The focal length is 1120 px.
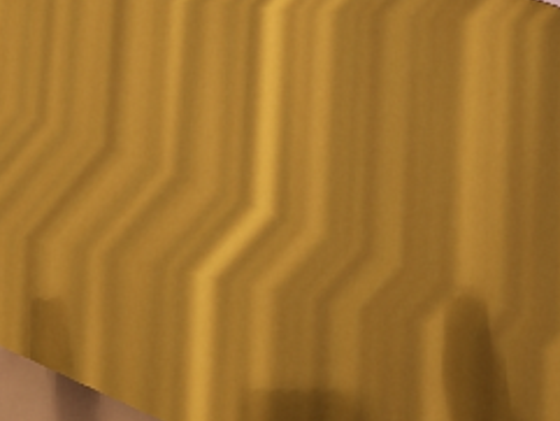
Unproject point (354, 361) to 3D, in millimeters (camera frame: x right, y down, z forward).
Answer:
(16, 34, 264)

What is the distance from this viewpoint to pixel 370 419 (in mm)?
263

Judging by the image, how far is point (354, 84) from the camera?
26.6 cm

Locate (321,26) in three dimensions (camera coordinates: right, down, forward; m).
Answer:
(0.010, -0.043, 0.268)

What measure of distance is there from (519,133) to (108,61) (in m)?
0.097

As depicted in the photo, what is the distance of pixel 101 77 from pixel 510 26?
0.096m

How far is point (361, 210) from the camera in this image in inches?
10.40

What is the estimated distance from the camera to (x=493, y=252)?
26.2 cm

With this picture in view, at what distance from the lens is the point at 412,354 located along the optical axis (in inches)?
10.33

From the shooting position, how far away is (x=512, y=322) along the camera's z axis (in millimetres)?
261

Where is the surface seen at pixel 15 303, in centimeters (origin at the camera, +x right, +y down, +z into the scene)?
(-6.4, 2.3, 27.0)

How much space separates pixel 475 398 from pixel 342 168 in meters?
0.059

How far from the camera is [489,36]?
0.265 m

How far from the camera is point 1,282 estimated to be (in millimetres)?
271

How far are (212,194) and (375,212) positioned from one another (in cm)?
3.8

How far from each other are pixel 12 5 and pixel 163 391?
0.334ft

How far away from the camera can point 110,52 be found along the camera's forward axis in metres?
0.270

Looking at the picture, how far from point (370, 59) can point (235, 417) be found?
0.292ft
